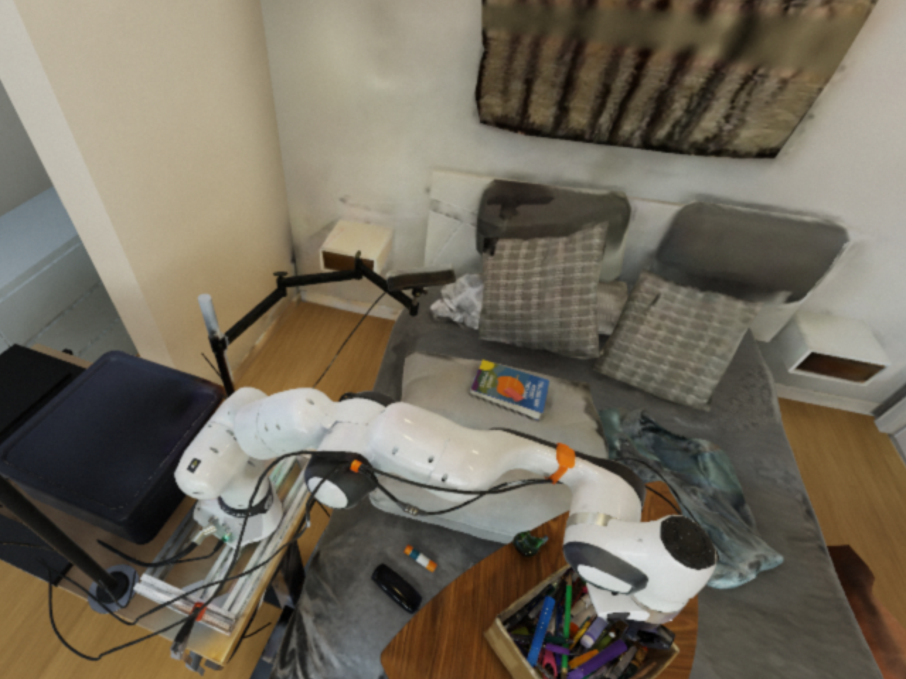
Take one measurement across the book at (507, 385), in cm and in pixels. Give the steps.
Actual span ≈ 23.6 cm
Endpoints: (477, 373), (544, 400)
Apparent span = √((544 - 477)² + (400 - 373)²) = 72 px
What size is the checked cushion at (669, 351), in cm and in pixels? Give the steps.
Actual span ≈ 49.2 cm
Endpoints: (648, 394), (701, 288)
Apparent span = √((701 - 648)² + (394 - 288)²) = 119 px
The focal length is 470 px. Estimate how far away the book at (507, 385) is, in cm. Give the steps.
Depth = focal length · actual span / apparent span = 470 · 23.6 / 72 = 154.1 cm
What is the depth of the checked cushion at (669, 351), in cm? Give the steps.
Depth = focal length · actual span / apparent span = 470 · 49.2 / 119 = 194.3 cm
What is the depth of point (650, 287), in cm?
193.2
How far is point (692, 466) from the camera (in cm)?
165.6
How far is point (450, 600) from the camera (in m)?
0.912
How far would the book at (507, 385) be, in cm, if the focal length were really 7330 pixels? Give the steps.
Depth = focal length · actual span / apparent span = 7330 · 23.6 / 72 = 2402.6 cm
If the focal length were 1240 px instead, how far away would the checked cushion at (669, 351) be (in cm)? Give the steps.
Depth = focal length · actual span / apparent span = 1240 · 49.2 / 119 = 512.7 cm
